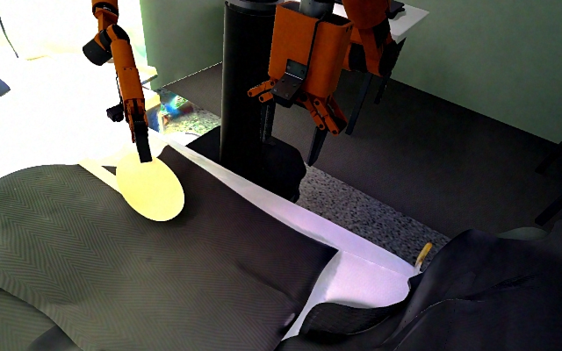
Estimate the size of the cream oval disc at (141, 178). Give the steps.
Physical size ≈ 15.2 cm
Edges: (122, 158), (177, 214)
Size in the image = sqrt((177 - 122)^2 + (214 - 158)^2) = 78 px
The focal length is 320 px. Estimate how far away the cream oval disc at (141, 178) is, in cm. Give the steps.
Depth = focal length * physical size / size in the image = 320 * 15.2 / 78 = 62.4 cm
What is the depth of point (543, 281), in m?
0.372
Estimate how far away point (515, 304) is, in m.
0.354
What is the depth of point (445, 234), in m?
1.731
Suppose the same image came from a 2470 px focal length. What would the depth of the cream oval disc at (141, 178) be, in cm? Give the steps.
Depth = focal length * physical size / size in the image = 2470 * 15.2 / 78 = 481.3 cm
